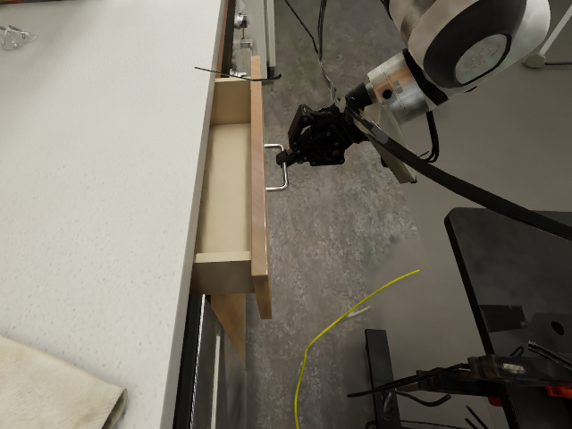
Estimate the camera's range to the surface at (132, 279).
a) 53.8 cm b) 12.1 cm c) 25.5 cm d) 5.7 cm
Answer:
c
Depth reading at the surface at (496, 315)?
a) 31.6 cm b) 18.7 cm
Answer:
a
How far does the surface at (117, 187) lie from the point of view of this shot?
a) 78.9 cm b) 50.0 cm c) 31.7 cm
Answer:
c
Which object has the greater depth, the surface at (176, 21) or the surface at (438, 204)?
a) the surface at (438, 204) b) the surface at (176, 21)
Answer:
a
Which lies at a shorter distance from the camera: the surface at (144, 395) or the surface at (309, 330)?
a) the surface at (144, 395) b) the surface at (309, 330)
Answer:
a
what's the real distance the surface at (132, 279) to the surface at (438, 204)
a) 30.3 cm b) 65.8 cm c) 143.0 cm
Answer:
c
